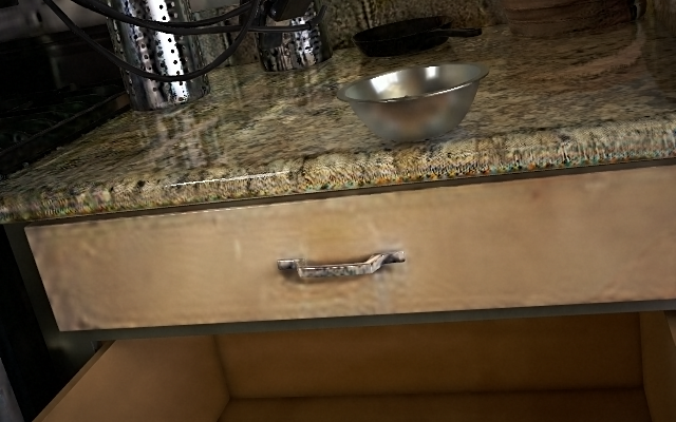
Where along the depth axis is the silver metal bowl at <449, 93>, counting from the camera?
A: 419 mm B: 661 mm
B
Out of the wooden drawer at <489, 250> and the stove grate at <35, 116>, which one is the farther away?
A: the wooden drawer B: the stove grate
B
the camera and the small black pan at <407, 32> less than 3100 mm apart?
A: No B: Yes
B
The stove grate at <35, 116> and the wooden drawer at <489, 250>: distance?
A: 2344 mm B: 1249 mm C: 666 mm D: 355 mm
C
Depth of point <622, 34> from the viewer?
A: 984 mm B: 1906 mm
A
